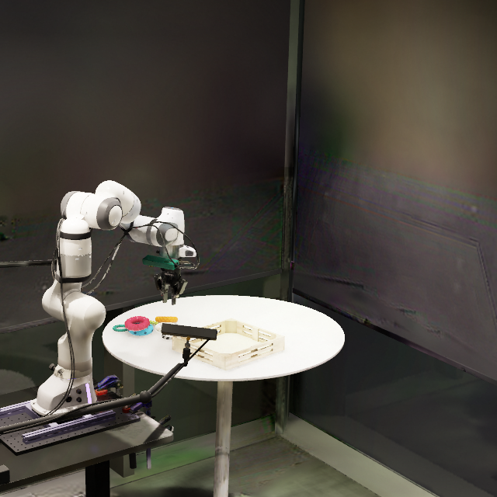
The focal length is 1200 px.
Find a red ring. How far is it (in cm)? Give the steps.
Position in the image: (135, 327)
Edge pixels: (124, 325), (149, 321)
Apparent size = √((149 − 124)² + (325 − 321)²) = 25 px
Real size ≈ 9.6 cm
Depth = focal length × real size / apparent size = 1200 × 9.6 / 25 = 460.8 cm
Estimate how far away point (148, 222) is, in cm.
426.1
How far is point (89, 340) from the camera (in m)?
3.962
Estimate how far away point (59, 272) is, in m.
3.874
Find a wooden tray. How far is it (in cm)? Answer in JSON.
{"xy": [224, 356], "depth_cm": 418.6}
